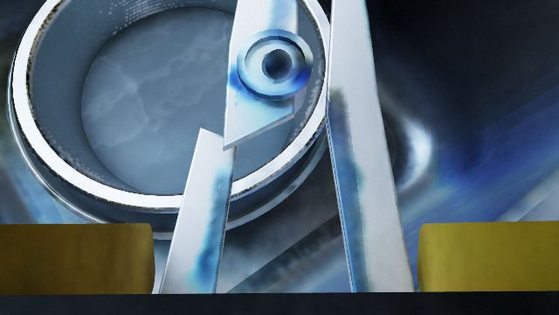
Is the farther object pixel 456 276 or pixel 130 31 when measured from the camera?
pixel 130 31

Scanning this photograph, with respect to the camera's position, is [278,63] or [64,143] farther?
[64,143]

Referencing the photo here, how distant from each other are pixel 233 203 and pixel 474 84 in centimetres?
18.6

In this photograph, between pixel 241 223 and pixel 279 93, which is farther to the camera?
pixel 241 223

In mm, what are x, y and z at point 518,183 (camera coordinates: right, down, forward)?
(104, 11, 192)

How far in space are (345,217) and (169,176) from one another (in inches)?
8.38

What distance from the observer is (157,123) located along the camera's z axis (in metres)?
0.31

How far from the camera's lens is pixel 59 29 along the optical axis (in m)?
0.29

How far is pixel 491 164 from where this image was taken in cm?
26.6

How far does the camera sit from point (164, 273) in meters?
0.10

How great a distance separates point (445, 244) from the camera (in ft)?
0.28

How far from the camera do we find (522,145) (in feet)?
0.81

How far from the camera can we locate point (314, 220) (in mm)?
335

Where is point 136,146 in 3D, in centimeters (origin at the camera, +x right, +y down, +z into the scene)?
(-9.7, -0.7, 30.0)

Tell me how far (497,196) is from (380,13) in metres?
0.21

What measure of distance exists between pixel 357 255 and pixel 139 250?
0.153 feet

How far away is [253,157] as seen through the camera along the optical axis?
30.3cm
